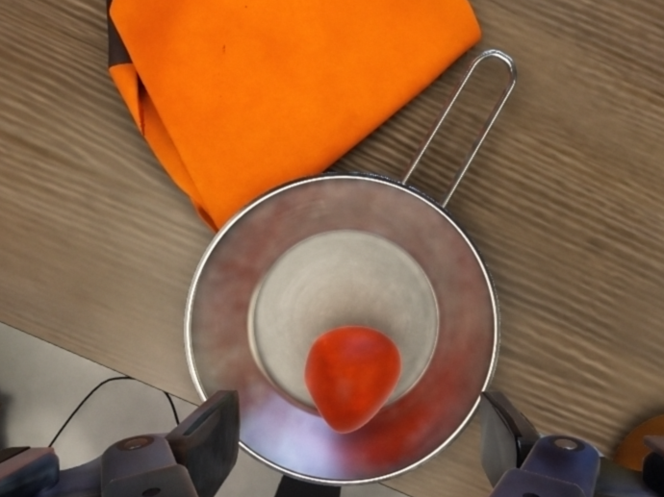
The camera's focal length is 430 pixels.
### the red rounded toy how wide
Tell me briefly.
I'd say 4.1 cm.

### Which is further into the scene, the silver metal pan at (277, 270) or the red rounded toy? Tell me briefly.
The silver metal pan is the farther one.

